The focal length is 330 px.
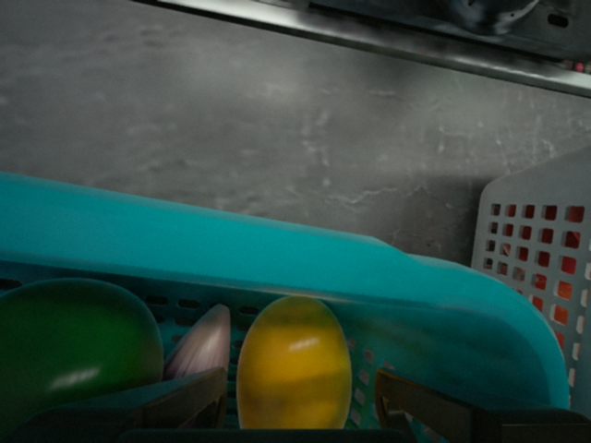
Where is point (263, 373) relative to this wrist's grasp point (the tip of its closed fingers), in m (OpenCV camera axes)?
(-0.016, -0.005, 0.001)

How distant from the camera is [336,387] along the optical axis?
141mm

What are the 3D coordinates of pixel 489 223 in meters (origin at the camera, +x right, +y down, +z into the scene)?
(0.113, 0.001, 0.191)

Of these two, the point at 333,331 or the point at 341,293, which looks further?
the point at 333,331

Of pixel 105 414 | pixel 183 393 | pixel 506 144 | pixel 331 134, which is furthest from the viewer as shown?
pixel 506 144

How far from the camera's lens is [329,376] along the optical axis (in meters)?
0.139

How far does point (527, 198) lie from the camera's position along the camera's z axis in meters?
0.160

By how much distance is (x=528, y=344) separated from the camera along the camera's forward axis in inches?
3.59

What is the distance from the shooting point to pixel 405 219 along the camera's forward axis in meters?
0.201

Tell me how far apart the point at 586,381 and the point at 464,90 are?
165 mm

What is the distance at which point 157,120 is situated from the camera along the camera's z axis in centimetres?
16.3

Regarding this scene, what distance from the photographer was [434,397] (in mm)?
82

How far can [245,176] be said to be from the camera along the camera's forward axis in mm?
176

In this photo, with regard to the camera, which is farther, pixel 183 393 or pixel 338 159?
pixel 338 159

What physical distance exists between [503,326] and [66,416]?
104mm

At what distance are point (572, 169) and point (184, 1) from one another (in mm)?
196

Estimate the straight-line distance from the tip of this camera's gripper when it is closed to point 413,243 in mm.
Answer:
114

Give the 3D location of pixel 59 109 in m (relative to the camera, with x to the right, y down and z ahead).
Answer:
(-0.110, -0.052, 0.153)

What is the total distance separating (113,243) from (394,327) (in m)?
0.118

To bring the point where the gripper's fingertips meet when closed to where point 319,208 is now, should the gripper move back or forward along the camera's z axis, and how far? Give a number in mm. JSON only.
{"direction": "forward", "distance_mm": 55}

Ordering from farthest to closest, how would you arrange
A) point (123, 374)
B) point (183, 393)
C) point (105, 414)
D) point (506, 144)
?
point (506, 144) → point (123, 374) → point (183, 393) → point (105, 414)

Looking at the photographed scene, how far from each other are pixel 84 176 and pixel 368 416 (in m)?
0.177

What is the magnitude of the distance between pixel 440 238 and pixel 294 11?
15.9 cm

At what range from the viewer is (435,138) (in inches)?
7.92

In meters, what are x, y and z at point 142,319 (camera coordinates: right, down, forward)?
(-0.062, 0.040, 0.132)

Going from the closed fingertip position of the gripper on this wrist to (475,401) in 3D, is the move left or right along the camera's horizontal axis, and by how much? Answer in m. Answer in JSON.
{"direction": "right", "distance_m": 0.036}

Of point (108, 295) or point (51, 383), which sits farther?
point (108, 295)
